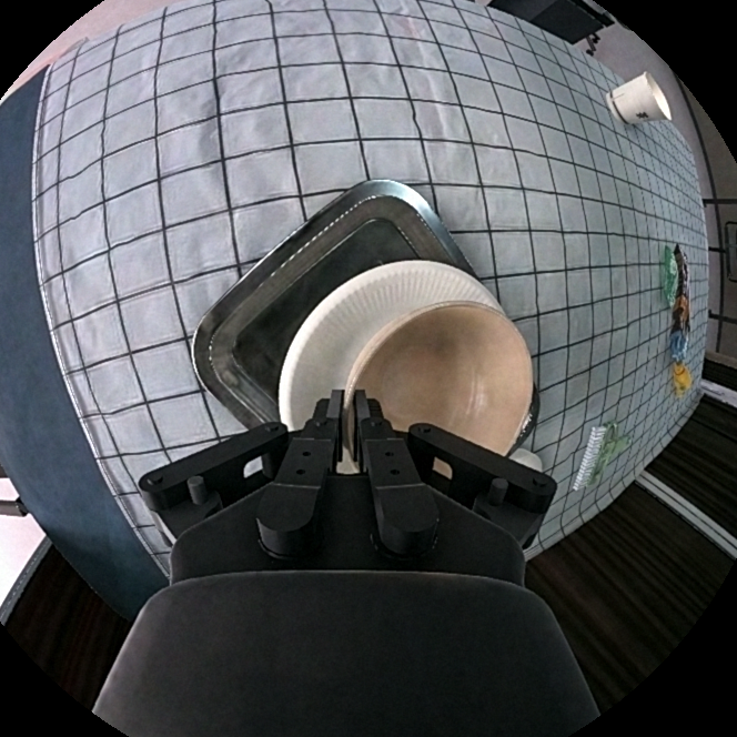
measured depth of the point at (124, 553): 20.0 centimetres
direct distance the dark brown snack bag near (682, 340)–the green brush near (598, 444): 27.7 centimetres
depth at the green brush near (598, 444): 31.8 centimetres
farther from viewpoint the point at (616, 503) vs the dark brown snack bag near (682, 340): the point at (616, 503)
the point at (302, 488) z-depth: 6.4 centimetres
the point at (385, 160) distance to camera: 17.4 centimetres
